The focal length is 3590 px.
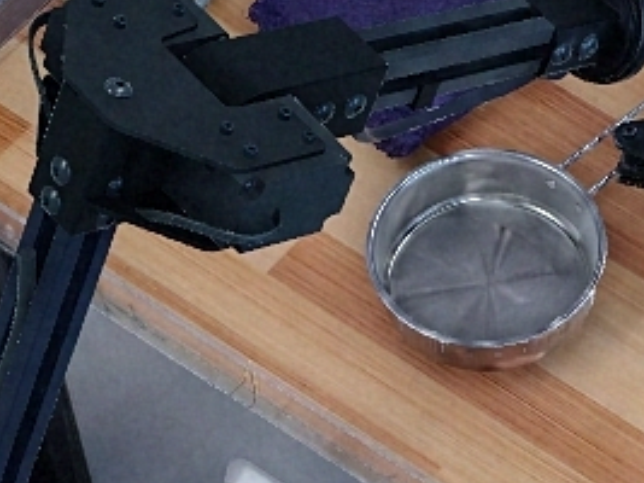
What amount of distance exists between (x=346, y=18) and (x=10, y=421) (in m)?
0.447

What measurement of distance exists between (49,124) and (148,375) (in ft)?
1.645

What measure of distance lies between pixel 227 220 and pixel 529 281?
0.414 metres

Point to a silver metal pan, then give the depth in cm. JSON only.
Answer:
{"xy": [449, 278], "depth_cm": 149.8}

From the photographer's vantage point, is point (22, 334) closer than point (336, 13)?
Yes

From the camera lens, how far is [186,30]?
113.9cm

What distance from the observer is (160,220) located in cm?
110.2

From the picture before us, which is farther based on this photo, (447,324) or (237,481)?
(237,481)

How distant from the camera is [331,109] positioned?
3.784ft

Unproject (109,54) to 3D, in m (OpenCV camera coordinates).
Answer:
(-0.066, -0.058, 1.114)

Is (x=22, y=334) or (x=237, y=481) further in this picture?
(x=237, y=481)

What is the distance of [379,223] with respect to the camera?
148.4cm

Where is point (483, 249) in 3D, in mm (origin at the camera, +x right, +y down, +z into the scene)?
(68, 4, 1505)

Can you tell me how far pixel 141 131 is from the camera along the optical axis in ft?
3.566

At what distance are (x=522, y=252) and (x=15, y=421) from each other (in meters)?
0.388

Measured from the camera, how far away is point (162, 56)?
112.2 centimetres

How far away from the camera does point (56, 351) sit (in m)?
1.156

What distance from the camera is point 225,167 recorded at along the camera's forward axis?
3.568ft
